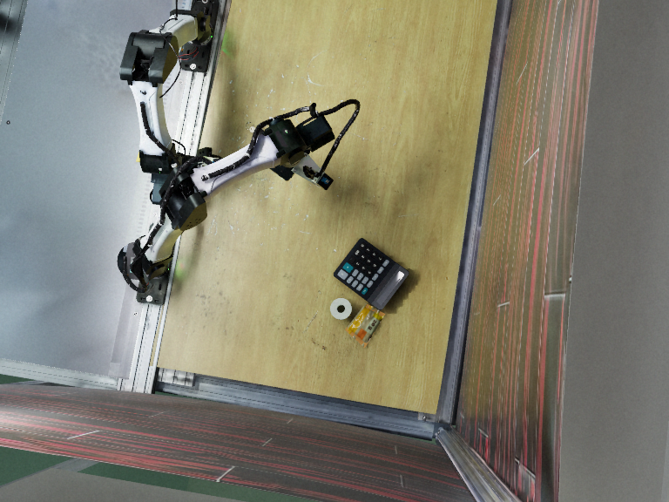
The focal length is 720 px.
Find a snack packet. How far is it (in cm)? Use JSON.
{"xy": [369, 316], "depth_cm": 173.9}
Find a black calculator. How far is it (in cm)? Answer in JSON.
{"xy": [361, 271], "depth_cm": 175.5}
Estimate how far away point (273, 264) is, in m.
1.784
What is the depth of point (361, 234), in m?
1.783
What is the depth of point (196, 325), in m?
1.774
